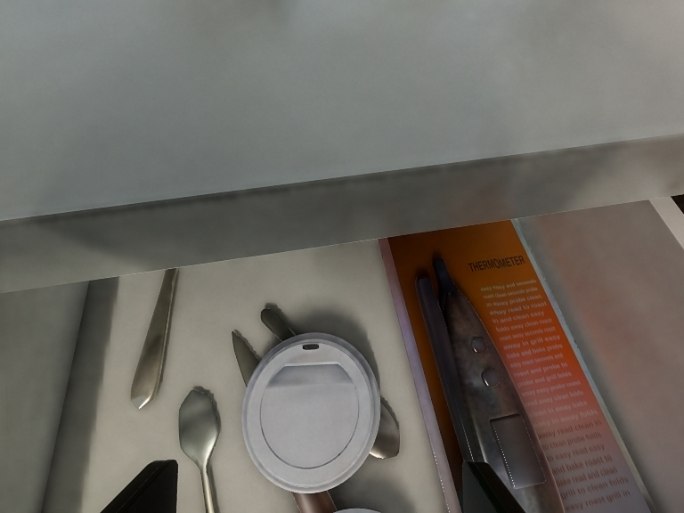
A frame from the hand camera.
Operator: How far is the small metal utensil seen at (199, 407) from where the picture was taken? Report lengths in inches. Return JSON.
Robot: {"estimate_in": 6.9}
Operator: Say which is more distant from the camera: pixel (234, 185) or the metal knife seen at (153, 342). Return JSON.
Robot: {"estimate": "metal knife seen at (153, 342)"}
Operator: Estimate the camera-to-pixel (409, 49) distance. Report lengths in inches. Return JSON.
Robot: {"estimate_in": 3.1}
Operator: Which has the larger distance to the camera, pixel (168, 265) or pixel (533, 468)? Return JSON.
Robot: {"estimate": "pixel (533, 468)"}
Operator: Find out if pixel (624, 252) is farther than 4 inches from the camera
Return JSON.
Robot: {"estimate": true}
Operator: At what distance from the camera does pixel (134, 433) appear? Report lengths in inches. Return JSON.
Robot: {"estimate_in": 6.7}
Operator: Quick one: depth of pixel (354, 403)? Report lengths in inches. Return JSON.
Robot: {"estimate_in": 6.1}
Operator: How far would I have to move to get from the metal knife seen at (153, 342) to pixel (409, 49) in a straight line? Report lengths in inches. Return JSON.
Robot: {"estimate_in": 9.2}
